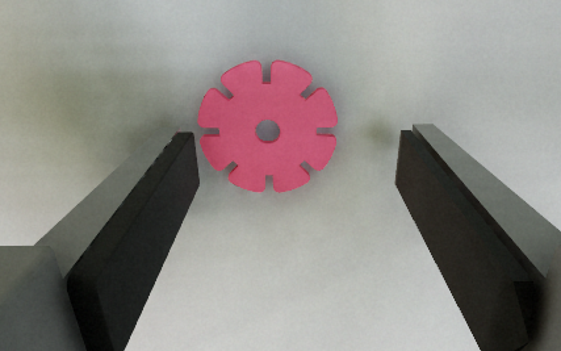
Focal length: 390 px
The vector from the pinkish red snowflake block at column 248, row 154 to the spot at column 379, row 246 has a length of 4 cm.
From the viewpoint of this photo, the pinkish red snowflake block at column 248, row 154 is 9 cm away.
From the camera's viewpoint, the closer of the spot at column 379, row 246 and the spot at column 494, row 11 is the spot at column 494, row 11.
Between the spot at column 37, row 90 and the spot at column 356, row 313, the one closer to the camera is the spot at column 37, row 90.
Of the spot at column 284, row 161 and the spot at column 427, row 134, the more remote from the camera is the spot at column 284, row 161.
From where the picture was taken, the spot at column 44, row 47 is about 9 cm away.
